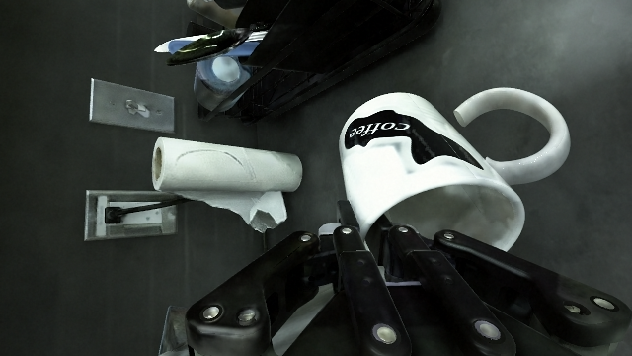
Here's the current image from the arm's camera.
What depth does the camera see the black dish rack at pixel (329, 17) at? approx. 23.6 cm
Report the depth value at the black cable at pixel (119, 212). approx. 33.5 cm
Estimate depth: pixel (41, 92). approx. 35.8 cm
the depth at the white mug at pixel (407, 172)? approx. 13.0 cm
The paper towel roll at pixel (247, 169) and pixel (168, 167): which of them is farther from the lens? the paper towel roll at pixel (247, 169)
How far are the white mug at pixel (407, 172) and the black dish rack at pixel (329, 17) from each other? approx. 17.6 cm
